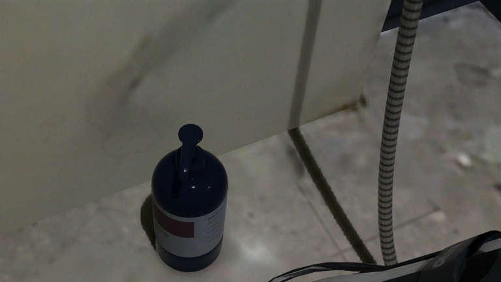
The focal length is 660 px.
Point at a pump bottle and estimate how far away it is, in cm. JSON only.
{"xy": [194, 207], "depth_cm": 58.5}
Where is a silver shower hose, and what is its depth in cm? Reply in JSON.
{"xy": [385, 183], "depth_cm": 59.9}
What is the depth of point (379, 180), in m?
0.601
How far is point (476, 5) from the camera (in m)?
0.980
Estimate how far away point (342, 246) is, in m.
0.723
